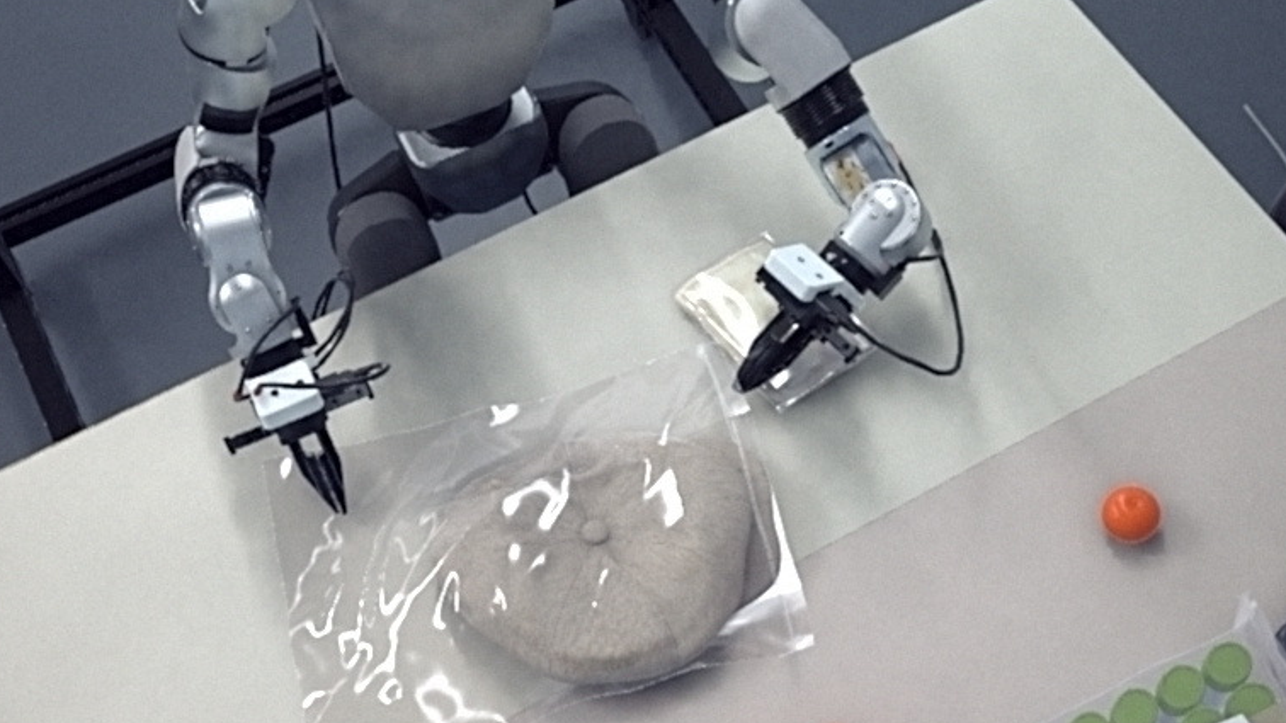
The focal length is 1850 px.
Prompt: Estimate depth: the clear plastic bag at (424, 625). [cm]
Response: I'd estimate 140 centimetres.

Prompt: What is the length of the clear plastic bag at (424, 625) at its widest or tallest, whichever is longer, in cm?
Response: around 39 centimetres

